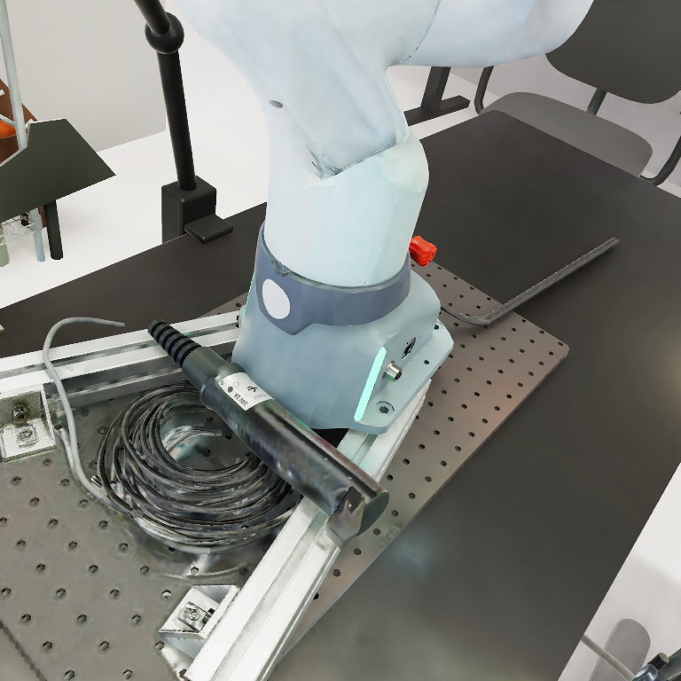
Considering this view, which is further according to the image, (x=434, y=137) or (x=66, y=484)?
(x=434, y=137)

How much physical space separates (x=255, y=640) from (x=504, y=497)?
278 mm

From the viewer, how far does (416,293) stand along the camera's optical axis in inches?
21.36

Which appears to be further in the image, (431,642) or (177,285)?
(177,285)

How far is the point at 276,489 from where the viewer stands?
0.50m

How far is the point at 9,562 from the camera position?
45.2 centimetres

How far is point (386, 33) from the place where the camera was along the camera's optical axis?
1.078 feet

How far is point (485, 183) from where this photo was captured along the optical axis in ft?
3.42

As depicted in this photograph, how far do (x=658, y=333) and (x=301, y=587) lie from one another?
608mm

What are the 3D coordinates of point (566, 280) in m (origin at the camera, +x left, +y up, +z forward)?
(-0.310, 0.082, 0.872)

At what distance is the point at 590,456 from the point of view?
643 millimetres

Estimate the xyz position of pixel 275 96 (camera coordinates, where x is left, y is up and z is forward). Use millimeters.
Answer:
(36, 136, 354)

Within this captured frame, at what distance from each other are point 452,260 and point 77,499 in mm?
559

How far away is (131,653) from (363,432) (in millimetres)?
235

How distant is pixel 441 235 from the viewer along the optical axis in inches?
35.38

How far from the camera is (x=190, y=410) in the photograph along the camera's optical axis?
0.56 metres

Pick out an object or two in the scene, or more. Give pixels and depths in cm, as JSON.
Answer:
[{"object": "grey cable", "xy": [80, 470], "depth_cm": 50.5}, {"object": "black cylinder", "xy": [334, 491], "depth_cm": 45.4}]

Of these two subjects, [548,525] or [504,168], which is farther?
[504,168]
